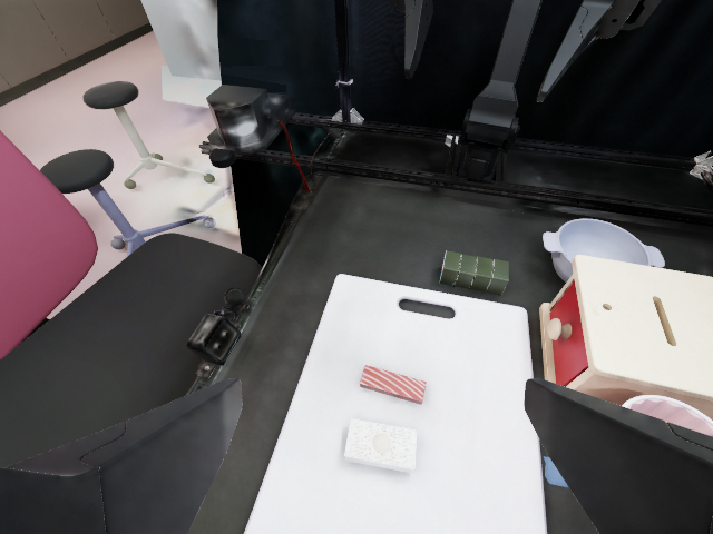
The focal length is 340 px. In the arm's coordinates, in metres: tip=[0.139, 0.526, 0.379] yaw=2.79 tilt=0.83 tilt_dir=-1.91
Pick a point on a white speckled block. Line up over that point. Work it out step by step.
White speckled block: at (373, 438)
Going straight down, the gripper lands at: (371, 501)
Error right in the picture ≈ 0.004 m
Error up in the picture ≈ 0.050 m
Picture right, in the arm's axes = (cos(yaw), sin(yaw)) = (cos(2.79), sin(2.79)) = (-0.939, 0.344)
Picture up, in the arm's axes = (-sin(yaw), cos(yaw)) = (-0.344, -0.939)
Move = error right * picture right + error up * picture up = 0.004 * (-0.939, 0.344) + 0.050 * (-0.344, -0.939) = (-0.021, -0.046) m
Goal = tip + move = (0.139, 0.526) + (-0.021, -0.046) = (0.118, 0.480) m
Distance to move = sqrt((-0.021)^2 + (-0.046)^2) = 0.051 m
Lined up to begin with (within 0.02 m)? 0.051 >= 0.02, so no
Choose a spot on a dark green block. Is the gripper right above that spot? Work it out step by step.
Dark green block: at (479, 277)
Going straight down, the gripper lands at: (371, 501)
Error right in the picture ≈ 0.160 m
Error up in the picture ≈ 0.256 m
Picture right, in the arm's axes = (cos(yaw), sin(yaw)) = (cos(2.79), sin(2.79)) = (-0.939, 0.344)
Picture up, in the arm's axes = (-sin(yaw), cos(yaw)) = (-0.344, -0.939)
Move = error right * picture right + error up * picture up = 0.160 * (-0.939, 0.344) + 0.256 * (-0.344, -0.939) = (-0.238, -0.185) m
Goal = tip + move = (0.139, 0.526) + (-0.238, -0.185) = (-0.099, 0.341) m
Distance to move = sqrt((-0.238)^2 + (-0.185)^2) = 0.301 m
Lined up (within 0.02 m)? 0.301 >= 0.02, so no
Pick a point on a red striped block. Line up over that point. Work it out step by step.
Red striped block: at (392, 379)
Going straight down, the gripper lands at: (371, 501)
Error right in the picture ≈ 0.028 m
Error up in the picture ≈ 0.117 m
Picture right, in the arm's axes = (cos(yaw), sin(yaw)) = (cos(2.79), sin(2.79)) = (-0.939, 0.344)
Picture up, in the arm's axes = (-sin(yaw), cos(yaw)) = (-0.344, -0.939)
Move = error right * picture right + error up * picture up = 0.028 * (-0.939, 0.344) + 0.117 * (-0.344, -0.939) = (-0.067, -0.100) m
Goal = tip + move = (0.139, 0.526) + (-0.067, -0.100) = (0.072, 0.426) m
Distance to move = sqrt((-0.067)^2 + (-0.100)^2) = 0.120 m
Lined up to begin with (within 0.02 m)? 0.120 >= 0.02, so no
